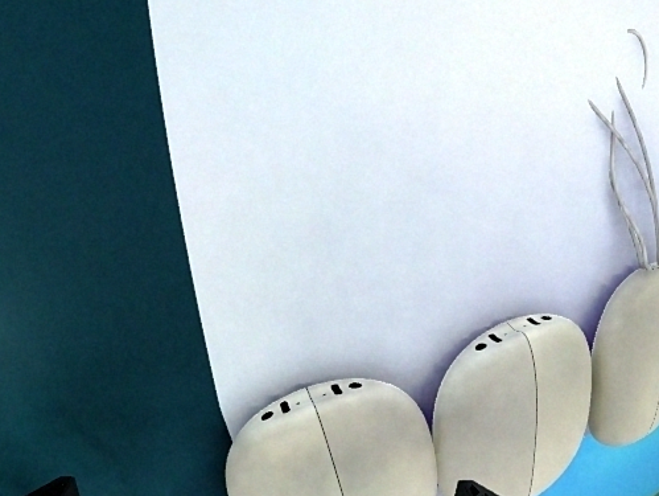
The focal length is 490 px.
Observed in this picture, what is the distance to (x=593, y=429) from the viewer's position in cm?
22.0

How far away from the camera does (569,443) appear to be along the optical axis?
0.671 feet

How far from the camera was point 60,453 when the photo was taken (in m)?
0.165

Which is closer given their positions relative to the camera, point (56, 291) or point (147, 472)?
point (56, 291)

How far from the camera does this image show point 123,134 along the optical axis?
0.491 ft

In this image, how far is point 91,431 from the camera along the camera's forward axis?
6.59 inches

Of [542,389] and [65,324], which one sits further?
[542,389]

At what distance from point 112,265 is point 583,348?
7.72 inches

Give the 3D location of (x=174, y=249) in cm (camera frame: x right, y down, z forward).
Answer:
(-5.3, 0.0, 16.3)

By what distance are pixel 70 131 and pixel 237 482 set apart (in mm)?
140

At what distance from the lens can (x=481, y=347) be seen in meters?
0.191

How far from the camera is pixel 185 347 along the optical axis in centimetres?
17.1

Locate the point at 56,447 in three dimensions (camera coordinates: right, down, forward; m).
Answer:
(-0.111, 0.081, 0.165)

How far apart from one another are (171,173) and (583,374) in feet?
0.628

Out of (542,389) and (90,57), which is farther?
(542,389)

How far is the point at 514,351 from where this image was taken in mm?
181

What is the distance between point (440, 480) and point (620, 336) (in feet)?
0.356

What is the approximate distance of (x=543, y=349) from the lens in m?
0.183

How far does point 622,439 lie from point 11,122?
31.8 cm

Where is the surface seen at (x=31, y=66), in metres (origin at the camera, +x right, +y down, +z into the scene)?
(-0.099, -0.064, 0.135)

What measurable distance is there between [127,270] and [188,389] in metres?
0.052
